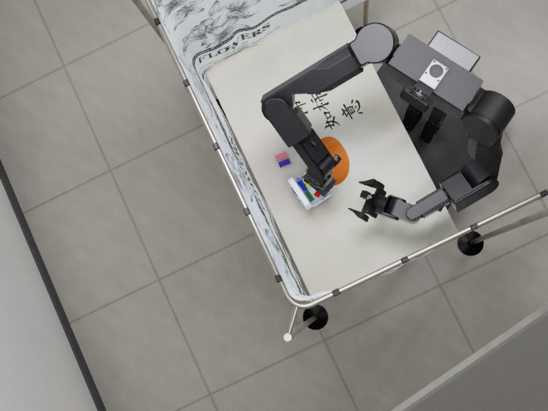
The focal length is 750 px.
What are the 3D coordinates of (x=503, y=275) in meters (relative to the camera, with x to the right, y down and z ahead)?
(1.065, 0.326, 3.461)

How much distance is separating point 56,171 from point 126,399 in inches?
46.40

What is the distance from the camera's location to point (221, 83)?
9.632ft

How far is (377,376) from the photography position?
3.467 m

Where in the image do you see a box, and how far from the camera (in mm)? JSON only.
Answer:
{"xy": [307, 203], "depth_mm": 2717}

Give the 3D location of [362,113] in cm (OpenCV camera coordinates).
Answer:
(34.1, -35.5, 286.5)

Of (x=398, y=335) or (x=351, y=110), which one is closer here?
(x=351, y=110)

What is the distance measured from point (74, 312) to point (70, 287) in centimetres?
12.4

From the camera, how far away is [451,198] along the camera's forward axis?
8.151ft

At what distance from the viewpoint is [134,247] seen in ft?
11.988

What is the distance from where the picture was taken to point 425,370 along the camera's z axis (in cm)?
344.7

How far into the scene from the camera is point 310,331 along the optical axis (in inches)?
138.63

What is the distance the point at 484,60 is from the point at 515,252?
0.930m

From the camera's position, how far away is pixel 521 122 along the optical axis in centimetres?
353.3

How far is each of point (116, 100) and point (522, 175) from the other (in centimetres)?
201.3

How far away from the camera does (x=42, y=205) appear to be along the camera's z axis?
372.7cm

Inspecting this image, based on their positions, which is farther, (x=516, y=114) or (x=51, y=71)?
(x=51, y=71)

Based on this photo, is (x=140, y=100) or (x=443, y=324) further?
(x=140, y=100)
